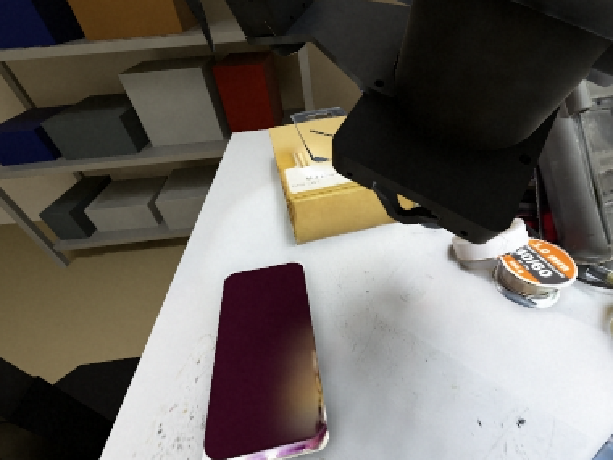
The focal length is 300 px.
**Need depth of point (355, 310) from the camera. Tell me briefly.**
Estimated at 9.7 inches.

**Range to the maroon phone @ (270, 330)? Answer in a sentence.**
The camera is 9.1 inches from the maroon phone @ (270, 330).

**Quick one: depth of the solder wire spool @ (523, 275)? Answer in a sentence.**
That's 8.3 inches.

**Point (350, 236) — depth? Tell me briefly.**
Estimated at 12.5 inches.

